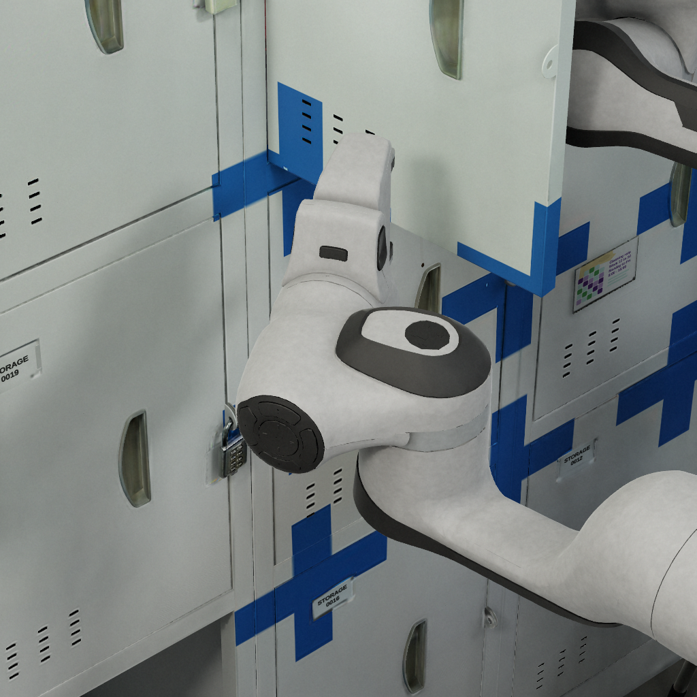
How far away does the combination padlock near [237, 453] sit from the point where this was shot?
Answer:
Approx. 2.3 m
Say which is more distant from the camera: pixel [455, 680] or pixel [189, 617].
Answer:
Pixel [455, 680]
The card near [614, 275] — depth?
Answer:
Approx. 2.5 m
Say the depth of pixel [181, 645].
Answer:
Approx. 2.6 m
What's the depth of pixel [233, 577] in this frame?
Answer:
Approx. 2.4 m
Estimate the true distance between the card near [614, 275] and the combination padlock near [237, 453].
Answer:
Approx. 0.5 m
So how far away from us is pixel [286, 354] in this picture?
Answer:
Approx. 1.7 m
